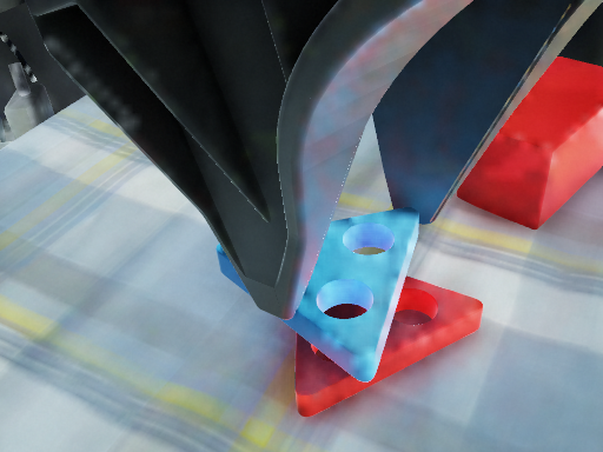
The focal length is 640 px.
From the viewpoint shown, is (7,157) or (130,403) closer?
(130,403)

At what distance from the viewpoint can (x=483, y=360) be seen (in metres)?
0.155

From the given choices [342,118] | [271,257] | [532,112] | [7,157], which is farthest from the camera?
[7,157]

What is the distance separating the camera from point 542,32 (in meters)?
0.118

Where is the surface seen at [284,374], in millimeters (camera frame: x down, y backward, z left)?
(36, -154, 4)

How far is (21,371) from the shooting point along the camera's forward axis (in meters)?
0.161

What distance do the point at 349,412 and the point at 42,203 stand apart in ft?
0.443

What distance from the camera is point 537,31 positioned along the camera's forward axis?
119 mm

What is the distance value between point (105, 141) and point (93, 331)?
10.5 centimetres

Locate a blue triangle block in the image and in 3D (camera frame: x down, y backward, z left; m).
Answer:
(359, 276), at (0.011, -0.147, -0.013)

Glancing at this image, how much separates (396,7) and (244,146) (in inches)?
2.58

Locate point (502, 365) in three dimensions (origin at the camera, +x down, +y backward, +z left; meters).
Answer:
(0.033, -0.154, -0.048)

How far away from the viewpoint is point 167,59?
10.2cm

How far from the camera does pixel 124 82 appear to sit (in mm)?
120

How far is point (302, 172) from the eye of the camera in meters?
0.088

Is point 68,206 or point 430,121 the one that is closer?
point 430,121

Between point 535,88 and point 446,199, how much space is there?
0.071m

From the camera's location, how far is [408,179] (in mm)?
162
